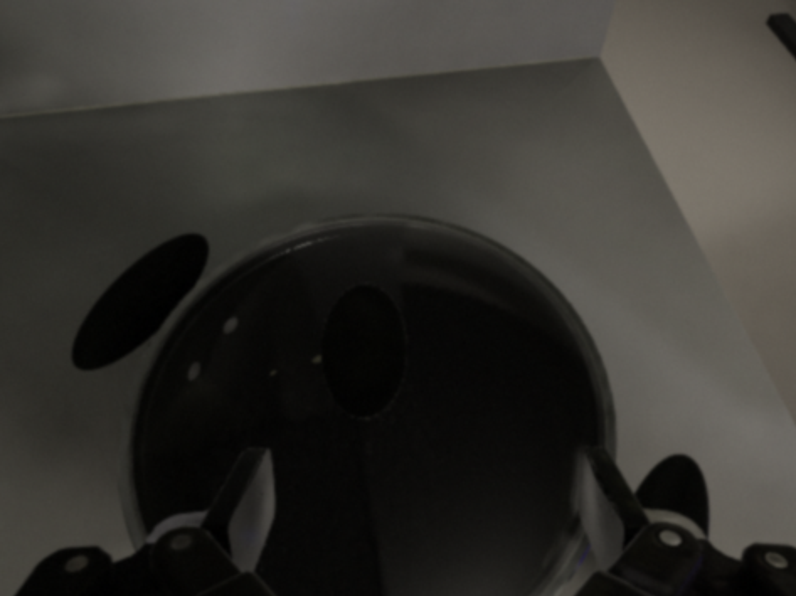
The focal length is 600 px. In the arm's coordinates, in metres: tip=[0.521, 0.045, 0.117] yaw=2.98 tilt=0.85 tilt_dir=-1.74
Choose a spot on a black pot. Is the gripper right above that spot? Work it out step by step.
Black pot: at (122, 308)
Going straight down, the gripper lands at: (425, 508)
Gap right in the picture ≈ -0.161 m
Gap up in the picture ≈ 0.109 m
Picture right, in the arm's axes = (cos(yaw), sin(yaw)) = (cos(2.98), sin(2.98)) = (-0.987, 0.161)
Picture up, in the arm's axes = (-sin(yaw), cos(yaw)) = (-0.161, -0.987)
Move = gap right · picture right + gap up · picture up = -0.161 · (-0.987, 0.161) + 0.109 · (-0.161, -0.987) = (0.141, -0.134) m
New position = tip + move = (0.521, 0.045) + (0.141, -0.134) = (0.662, -0.089) m
Length of the move = √(0.141² + (-0.134)²) = 0.195 m
Lined up (within 0.02 m)? 0.195 ≥ 0.02, so no
